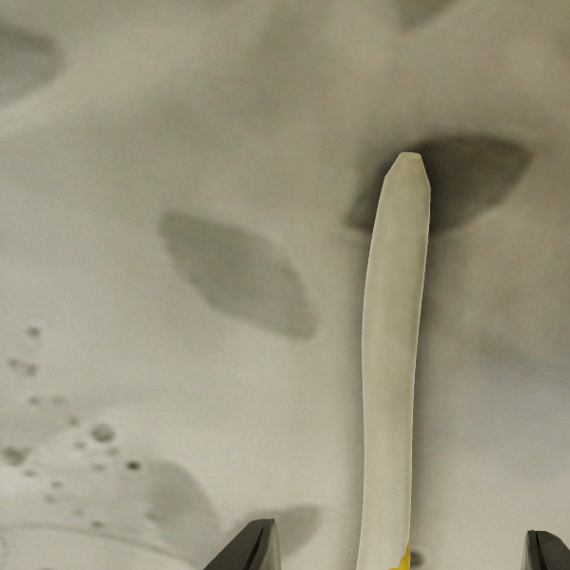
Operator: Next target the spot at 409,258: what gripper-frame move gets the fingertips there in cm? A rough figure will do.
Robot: The spot at 409,258 is 0 cm right, 3 cm up and 3 cm forward.
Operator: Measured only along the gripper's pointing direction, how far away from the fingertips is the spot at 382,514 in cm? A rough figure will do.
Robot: About 3 cm.
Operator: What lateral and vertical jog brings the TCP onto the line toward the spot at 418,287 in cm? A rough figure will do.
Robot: Move the gripper 0 cm right and 3 cm up.
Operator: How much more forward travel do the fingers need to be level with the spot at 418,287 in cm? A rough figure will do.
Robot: Around 3 cm to go.
